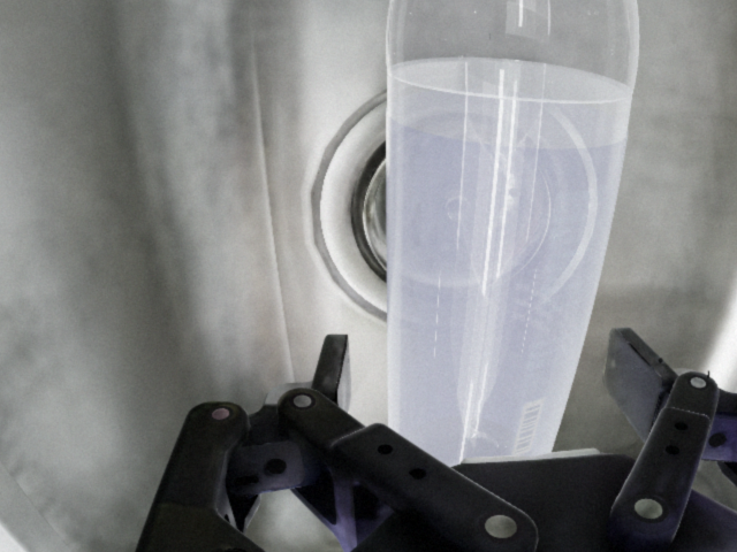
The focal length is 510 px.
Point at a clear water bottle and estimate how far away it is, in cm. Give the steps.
Position in the image: (507, 342)
Endpoints: (386, 154), (623, 154)
Size in pixels = 623 - 386 = 237 px
Real size: about 6.5 cm
Depth = focal length * real size / size in pixels = 510 * 6.5 / 237 = 14.0 cm
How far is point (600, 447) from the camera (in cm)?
27.8
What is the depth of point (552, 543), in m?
0.073
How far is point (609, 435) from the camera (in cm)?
27.3
